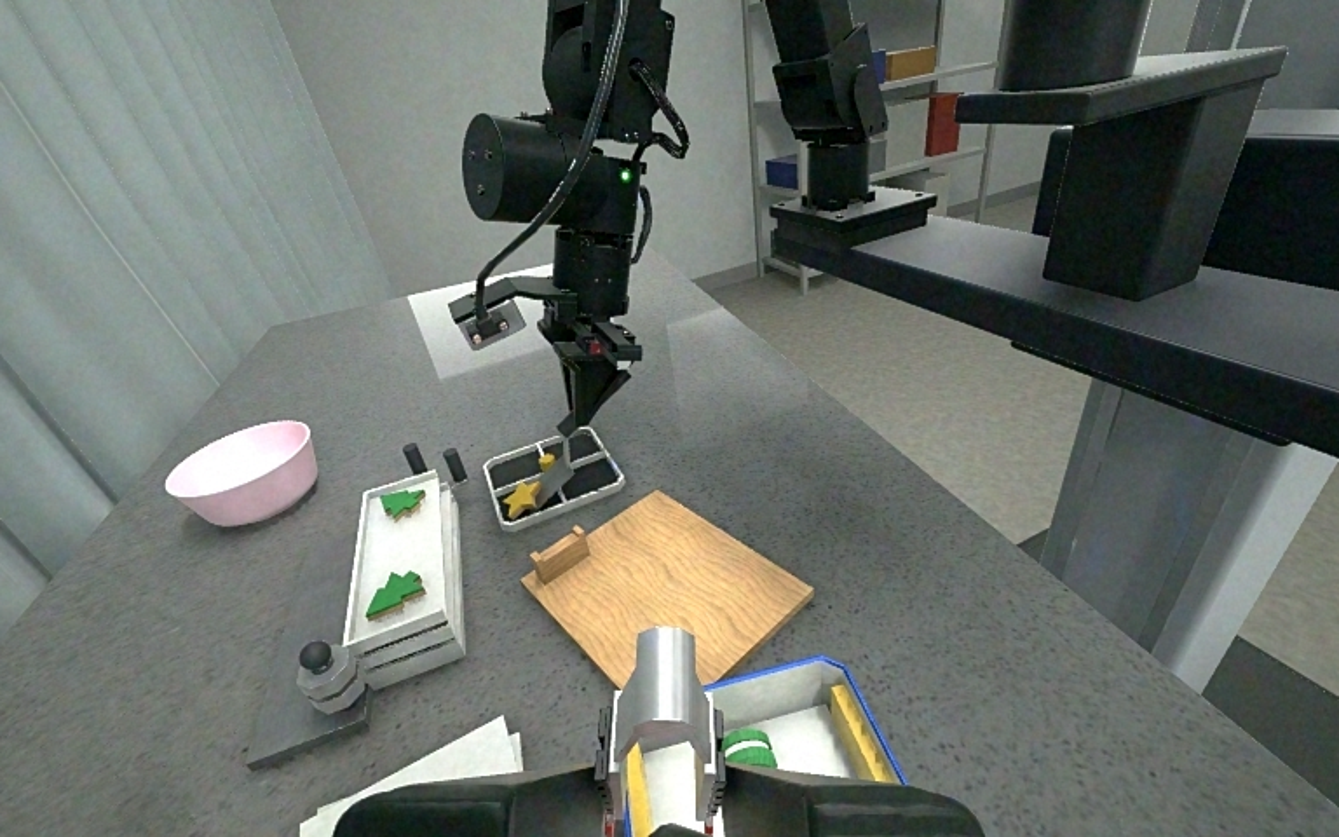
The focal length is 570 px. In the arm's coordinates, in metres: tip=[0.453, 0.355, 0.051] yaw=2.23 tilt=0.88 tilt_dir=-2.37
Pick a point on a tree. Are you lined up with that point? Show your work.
Tree: at (407, 586)
Spot straight below the gripper: below the image
Offset right in the image ≈ -0.183 m
Offset up in the image ≈ 0.169 m
Image right, in the arm's axes = (cos(yaw), sin(yaw)) = (cos(2.23), sin(2.23)) = (-0.612, 0.790)
Image up, in the arm's axes = (-sin(yaw), cos(yaw)) = (-0.790, -0.612)
Move = offset right · image right + offset up · image up = -0.183 · (-0.612, 0.790) + 0.169 · (-0.790, -0.612) = (-0.022, -0.248) m
New position = tip + move = (0.453, 0.355) + (-0.022, -0.248) = (0.431, 0.107) m
Distance to move = √((-0.022)² + (-0.248)²) = 0.249 m
Lined up (within 0.02 m)? 0.249 ≥ 0.02, so no
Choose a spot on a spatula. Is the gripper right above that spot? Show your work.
Spatula: at (562, 464)
Spot straight below the gripper: below the image
Offset right in the image ≈ -0.108 m
Offset up in the image ≈ 0.314 m
Image right, in the arm's axes = (cos(yaw), sin(yaw)) = (cos(2.23), sin(2.23)) = (-0.612, 0.790)
Image up, in the arm's axes = (-sin(yaw), cos(yaw)) = (-0.790, -0.612)
Move = offset right · image right + offset up · image up = -0.108 · (-0.612, 0.790) + 0.314 · (-0.790, -0.612) = (-0.182, -0.277) m
New position = tip + move = (0.453, 0.355) + (-0.182, -0.277) = (0.271, 0.078) m
Distance to move = √((-0.182)² + (-0.277)²) = 0.331 m
Lined up (within 0.02 m)? 0.331 ≥ 0.02, so no
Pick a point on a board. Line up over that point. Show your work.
Board: at (583, 581)
Spot straight below the gripper: below the image
Offset right in the image ≈ -0.078 m
Offset up in the image ≈ 0.196 m
Image right, in the arm's axes = (cos(yaw), sin(yaw)) = (cos(2.23), sin(2.23)) = (-0.612, 0.790)
Image up, in the arm's axes = (-sin(yaw), cos(yaw)) = (-0.790, -0.612)
Move = offset right · image right + offset up · image up = -0.078 · (-0.612, 0.790) + 0.196 · (-0.790, -0.612) = (-0.107, -0.182) m
New position = tip + move = (0.453, 0.355) + (-0.107, -0.182) = (0.346, 0.173) m
Distance to move = √((-0.107)² + (-0.182)²) = 0.211 m
Lined up before the move (within 0.02 m)? 0.211 ≥ 0.02, so no
